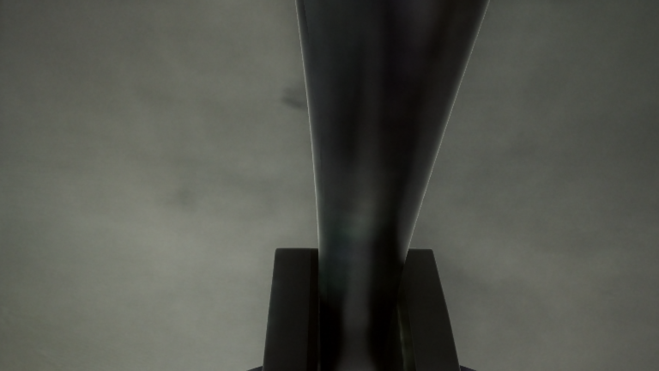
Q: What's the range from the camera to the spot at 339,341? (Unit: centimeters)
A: 10.0 cm.
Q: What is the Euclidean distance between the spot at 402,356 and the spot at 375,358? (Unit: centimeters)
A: 1.9 cm.
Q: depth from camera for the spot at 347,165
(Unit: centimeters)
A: 6.7 cm.
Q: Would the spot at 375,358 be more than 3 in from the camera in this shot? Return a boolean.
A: True
